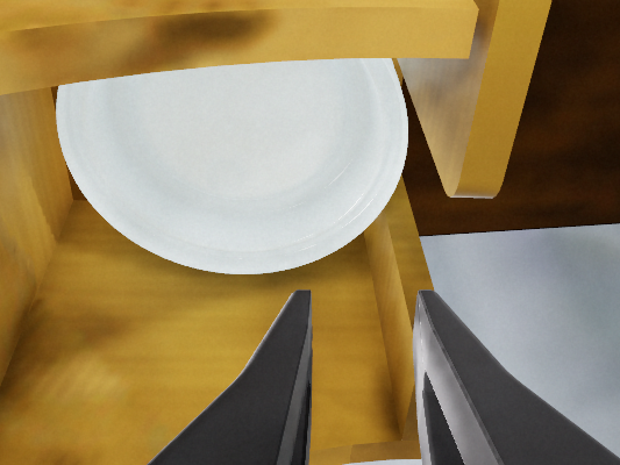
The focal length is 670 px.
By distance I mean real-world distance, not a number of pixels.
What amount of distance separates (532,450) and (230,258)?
0.481 feet

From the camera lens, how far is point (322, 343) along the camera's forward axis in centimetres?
19.3

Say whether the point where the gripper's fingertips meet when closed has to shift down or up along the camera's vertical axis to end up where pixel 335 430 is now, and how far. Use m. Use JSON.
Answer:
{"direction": "down", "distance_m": 0.035}

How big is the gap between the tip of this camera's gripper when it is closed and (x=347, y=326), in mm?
76

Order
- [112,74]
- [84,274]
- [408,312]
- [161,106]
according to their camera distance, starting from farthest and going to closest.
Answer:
[84,274], [161,106], [408,312], [112,74]

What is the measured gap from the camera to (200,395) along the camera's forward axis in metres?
0.176

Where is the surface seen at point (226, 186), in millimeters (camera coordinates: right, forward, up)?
(-25, 205, 14)

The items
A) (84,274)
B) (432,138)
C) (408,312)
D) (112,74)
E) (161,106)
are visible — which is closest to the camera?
(112,74)

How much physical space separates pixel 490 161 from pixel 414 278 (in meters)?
0.060

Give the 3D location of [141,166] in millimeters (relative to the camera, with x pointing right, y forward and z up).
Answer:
(-50, 203, 20)

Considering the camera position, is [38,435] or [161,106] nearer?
[38,435]

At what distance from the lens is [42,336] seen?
0.618ft

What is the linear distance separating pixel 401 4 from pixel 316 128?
0.297ft

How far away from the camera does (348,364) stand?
187 mm

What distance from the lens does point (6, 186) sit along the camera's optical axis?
17.7cm

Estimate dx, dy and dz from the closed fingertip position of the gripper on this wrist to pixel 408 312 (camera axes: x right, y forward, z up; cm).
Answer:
(1.4, 3.8, -0.4)

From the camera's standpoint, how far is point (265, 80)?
0.183 meters

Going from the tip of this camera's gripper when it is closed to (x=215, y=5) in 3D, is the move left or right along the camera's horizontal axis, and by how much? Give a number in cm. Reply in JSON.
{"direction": "left", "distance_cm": 2.3}

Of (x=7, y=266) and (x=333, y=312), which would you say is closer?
(x=7, y=266)

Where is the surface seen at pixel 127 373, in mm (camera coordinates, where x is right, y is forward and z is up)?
(-49, 180, -38)

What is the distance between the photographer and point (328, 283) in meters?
0.213

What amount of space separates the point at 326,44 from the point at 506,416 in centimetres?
6.0

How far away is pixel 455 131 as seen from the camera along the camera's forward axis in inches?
4.85

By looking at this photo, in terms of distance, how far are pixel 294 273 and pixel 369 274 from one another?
24mm

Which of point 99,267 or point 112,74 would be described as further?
point 99,267

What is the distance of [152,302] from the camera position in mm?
201

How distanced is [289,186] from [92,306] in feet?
0.222
